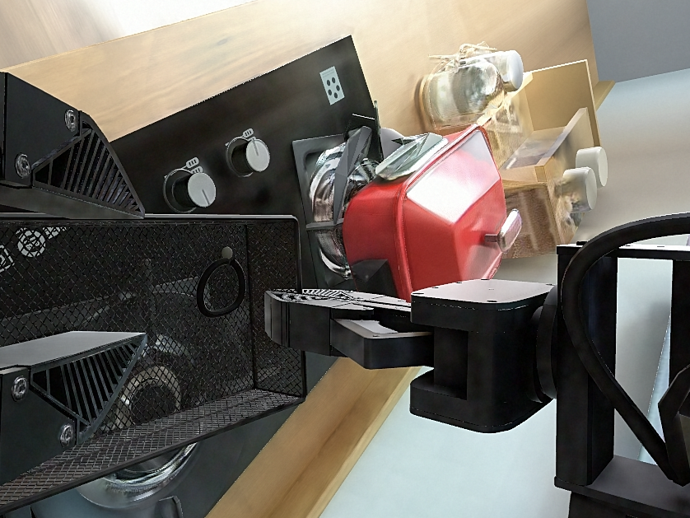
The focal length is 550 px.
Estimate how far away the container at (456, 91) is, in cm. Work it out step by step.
Physical span ≈ 8.5 cm
Opposite edges: (452, 69), (462, 116)
Span in pixels = √((462 - 452)² + (116 - 69)²) = 48 px
Distance from the camera = focal length · physical span / span in pixels = 550 · 8.5 / 48 = 97.4 cm
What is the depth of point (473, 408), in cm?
22.3
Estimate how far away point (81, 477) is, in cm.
23.3
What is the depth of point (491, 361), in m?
0.219
